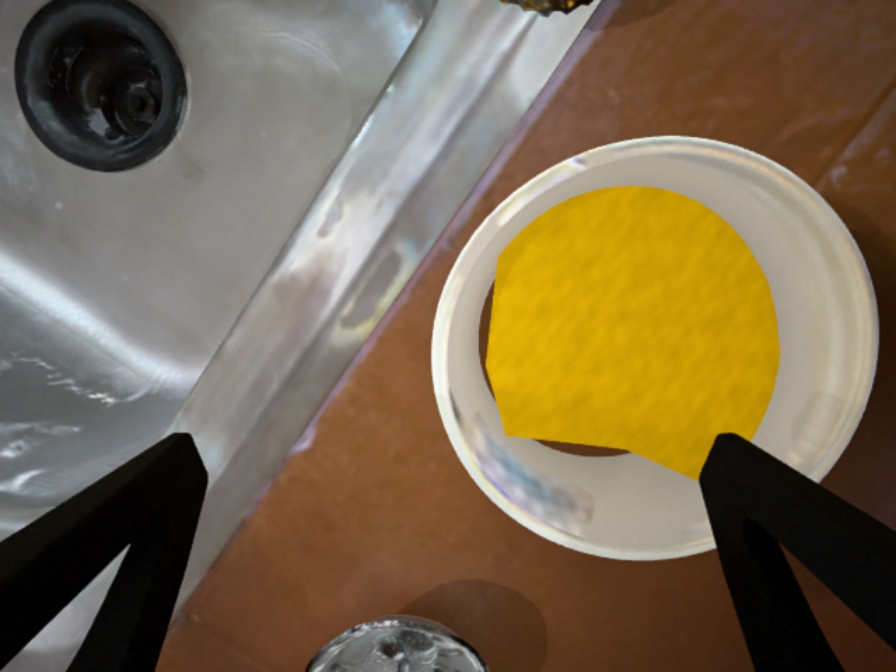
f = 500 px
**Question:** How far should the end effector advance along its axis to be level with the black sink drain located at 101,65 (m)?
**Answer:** About 0.354 m

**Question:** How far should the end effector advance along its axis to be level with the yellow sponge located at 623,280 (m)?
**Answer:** About 0.063 m

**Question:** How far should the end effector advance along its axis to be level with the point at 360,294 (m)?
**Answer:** About 0.105 m

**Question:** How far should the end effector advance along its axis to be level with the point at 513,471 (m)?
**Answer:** About 0.036 m

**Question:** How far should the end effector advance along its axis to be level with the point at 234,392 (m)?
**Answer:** About 0.097 m

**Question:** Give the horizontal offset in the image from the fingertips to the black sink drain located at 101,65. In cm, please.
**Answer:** 25.8 cm left

